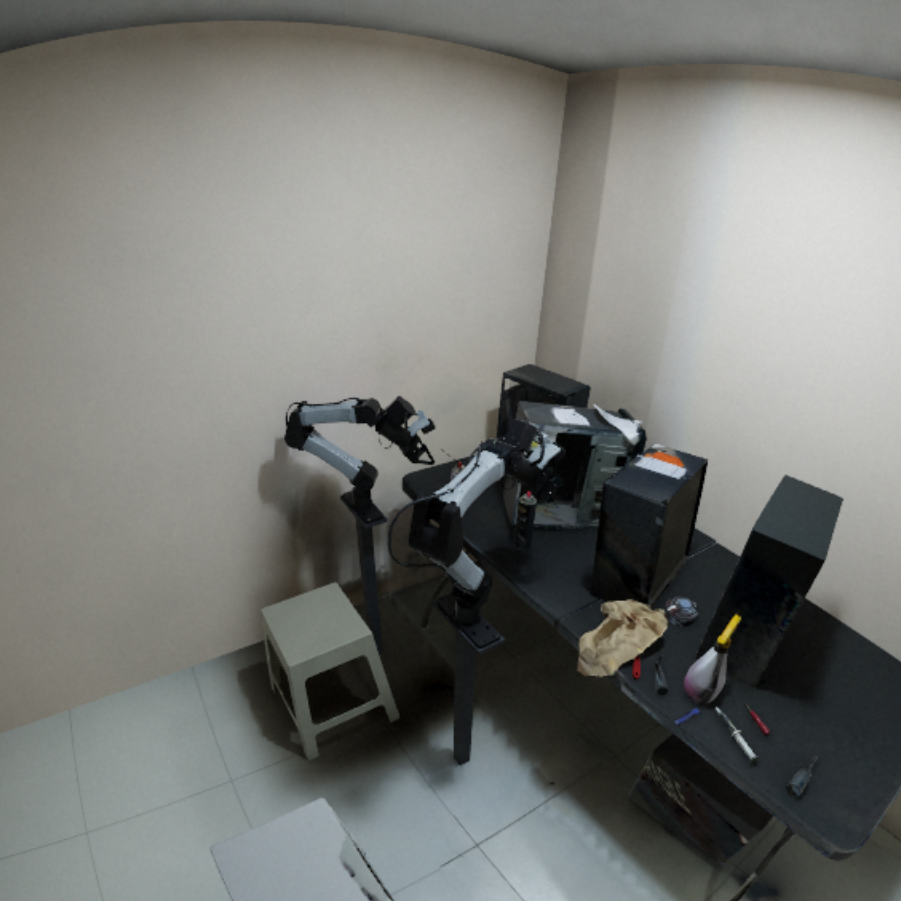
The length of the beige rag is about 22.7 cm.
The squeeze bottle at (702, 686) lies at roughly 109.3 cm from the camera.
The distance from the camera to the beige rag comes out to 124.5 cm.
Out of the white plastic stool at (277, 861) and the black pc case at (635, 539), the one further from the camera is the black pc case.
